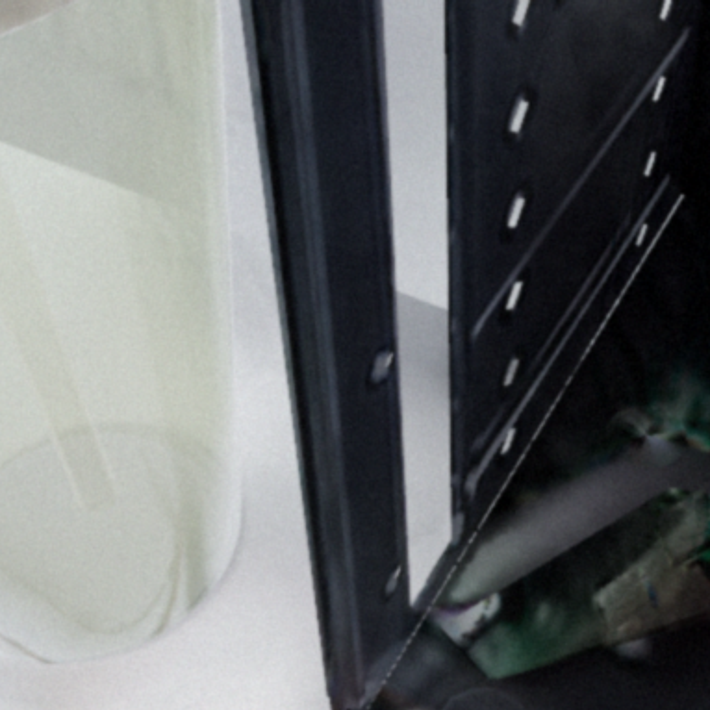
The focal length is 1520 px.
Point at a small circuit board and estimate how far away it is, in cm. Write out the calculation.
Location: (636, 577)
Opposite edges: (588, 537), (648, 637)
Size in the image = √((648 − 588)² + (637 − 537)²) = 117 px
Actual size ≈ 2.4 cm
Distance from the camera = focal length × actual size / size in the image = 1520 × 2.4 / 117 = 31.2 cm
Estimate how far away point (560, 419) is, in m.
0.33
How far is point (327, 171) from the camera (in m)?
0.20
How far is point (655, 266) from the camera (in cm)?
36.6
